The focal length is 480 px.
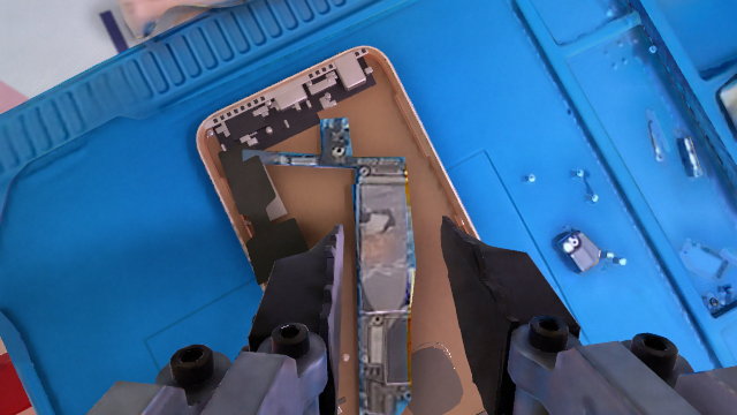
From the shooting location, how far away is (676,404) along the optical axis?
1.89 inches

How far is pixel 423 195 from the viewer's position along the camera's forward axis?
0.558ft

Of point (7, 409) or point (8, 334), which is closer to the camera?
point (8, 334)

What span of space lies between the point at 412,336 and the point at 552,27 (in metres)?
0.125

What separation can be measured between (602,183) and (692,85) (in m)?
0.044

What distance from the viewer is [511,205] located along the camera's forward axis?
0.173 m

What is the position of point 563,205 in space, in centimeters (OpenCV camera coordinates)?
(7.1, -0.1, 17.3)

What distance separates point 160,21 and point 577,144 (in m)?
0.162

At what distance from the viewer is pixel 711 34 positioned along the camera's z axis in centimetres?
17.5

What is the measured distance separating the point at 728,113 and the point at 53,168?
23.9 centimetres

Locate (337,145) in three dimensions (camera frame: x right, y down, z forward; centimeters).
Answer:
(-1.1, -2.2, 16.8)

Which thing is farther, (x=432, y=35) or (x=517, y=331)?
(x=432, y=35)

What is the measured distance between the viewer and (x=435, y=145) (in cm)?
17.5

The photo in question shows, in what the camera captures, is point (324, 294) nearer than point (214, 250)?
Yes

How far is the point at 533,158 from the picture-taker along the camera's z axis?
0.175 meters

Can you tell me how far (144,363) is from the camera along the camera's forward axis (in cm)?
16.8

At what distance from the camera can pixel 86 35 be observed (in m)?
0.179
